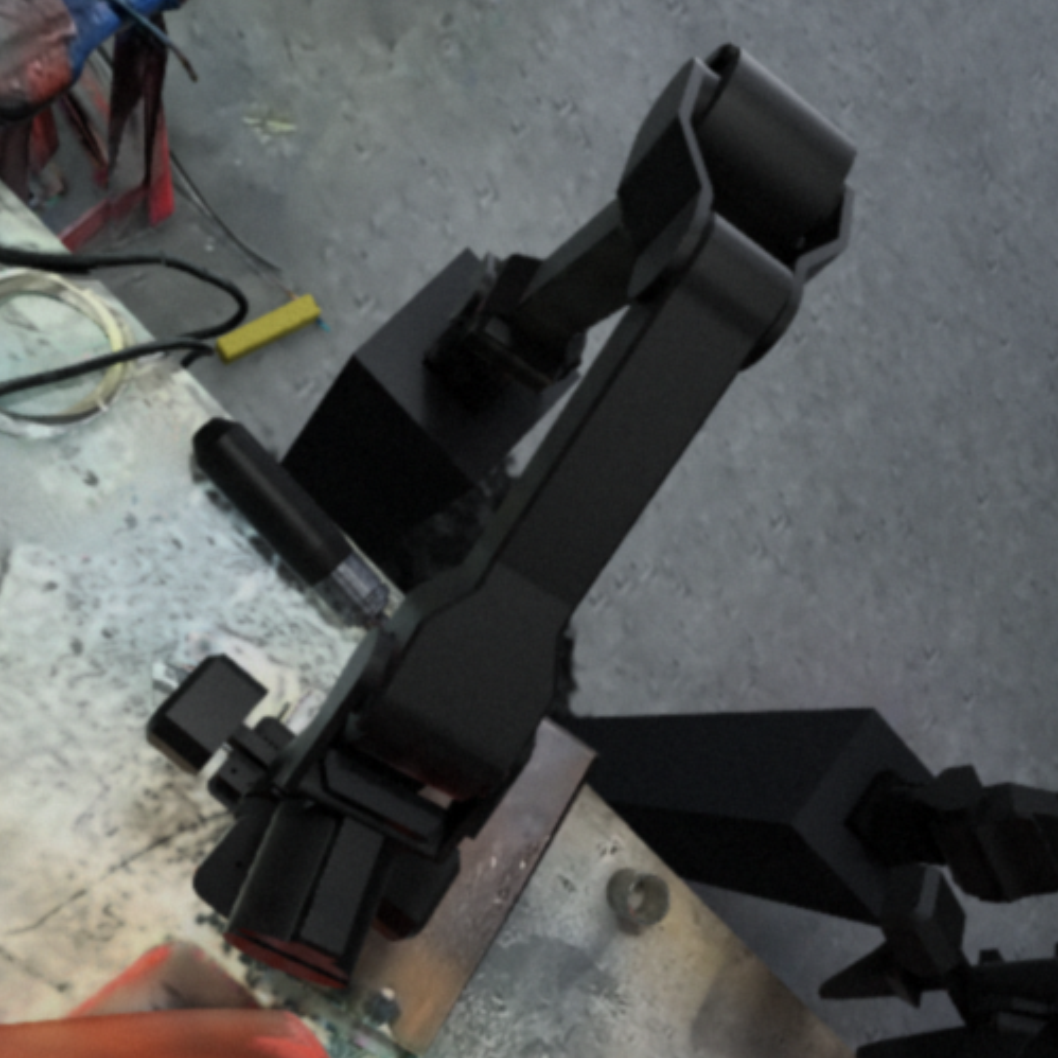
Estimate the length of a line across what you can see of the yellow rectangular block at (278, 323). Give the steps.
Real size ≈ 15.8 cm
Endpoints: (218, 354), (315, 305)
Size in pixels = sqrt((315 - 218)^2 + (354 - 305)^2) = 109 px
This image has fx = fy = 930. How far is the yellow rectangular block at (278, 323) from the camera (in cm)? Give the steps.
Depth = focal length * real size / size in pixels = 930 * 15.8 / 109 = 134.8 cm
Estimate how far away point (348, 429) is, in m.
0.822
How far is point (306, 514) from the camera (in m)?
0.647
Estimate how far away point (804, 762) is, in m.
0.859
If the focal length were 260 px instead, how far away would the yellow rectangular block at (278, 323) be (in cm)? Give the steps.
Depth = focal length * real size / size in pixels = 260 * 15.8 / 109 = 37.7 cm
